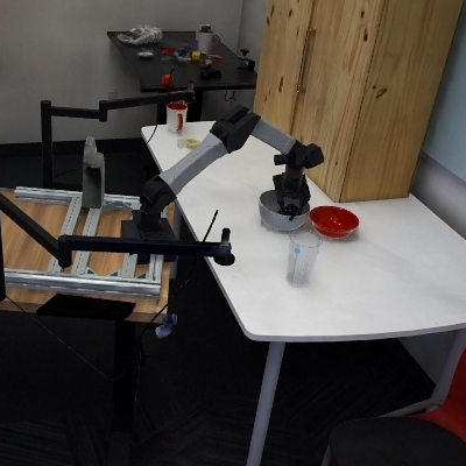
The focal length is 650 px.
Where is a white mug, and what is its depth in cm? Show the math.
Pixel: (175, 113)
Endpoints: (177, 102), (177, 133)
Apparent span = 133 - 102 = 31 px
Real span ≈ 14.0 cm
Depth = focal length × real span / apparent span = 650 × 14.0 / 31 = 293.5 cm
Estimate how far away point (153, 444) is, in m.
2.282
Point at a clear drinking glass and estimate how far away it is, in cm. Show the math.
Pixel: (306, 255)
Endpoints: (301, 286), (306, 230)
Apparent span = √((306 - 301)² + (286 - 230)²) = 56 px
Real span ≈ 16.1 cm
Depth = focal length × real span / apparent span = 650 × 16.1 / 56 = 186.9 cm
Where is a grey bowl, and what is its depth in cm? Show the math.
Pixel: (295, 224)
Endpoints: (260, 215), (305, 221)
Apparent span = √((305 - 260)² + (221 - 215)²) = 45 px
Real span ≈ 14.7 cm
Depth = focal length × real span / apparent span = 650 × 14.7 / 45 = 212.3 cm
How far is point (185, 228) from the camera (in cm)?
354.8
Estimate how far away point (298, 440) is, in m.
2.335
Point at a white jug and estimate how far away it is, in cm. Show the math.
Pixel: (207, 37)
Endpoints: (202, 55), (205, 24)
Apparent span = √((205 - 202)² + (55 - 24)²) = 31 px
Real span ≈ 16.3 cm
Depth = focal length × real span / apparent span = 650 × 16.3 / 31 = 341.8 cm
